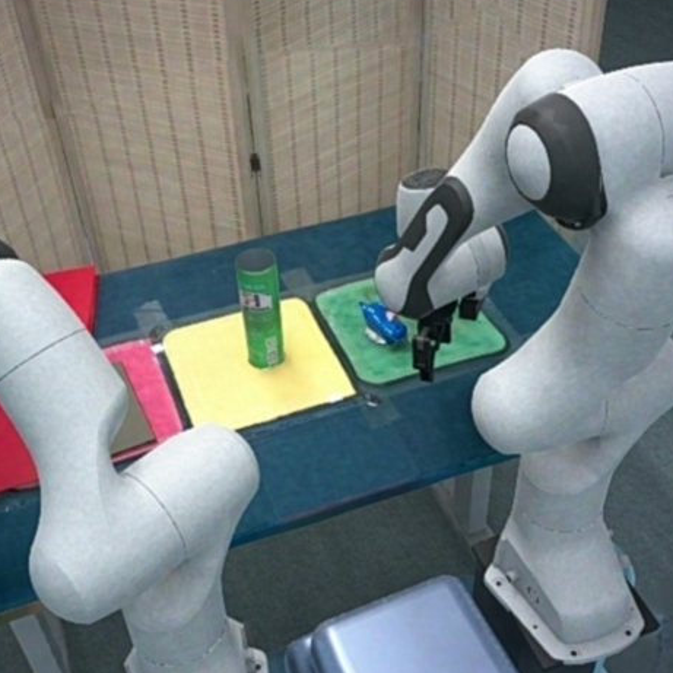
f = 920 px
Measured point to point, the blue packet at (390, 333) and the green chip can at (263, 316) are 0.23 m apart.
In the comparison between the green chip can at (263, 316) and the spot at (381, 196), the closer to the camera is the green chip can at (263, 316).
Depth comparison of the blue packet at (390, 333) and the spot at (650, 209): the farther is the blue packet at (390, 333).
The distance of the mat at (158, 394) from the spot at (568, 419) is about 0.80 m.
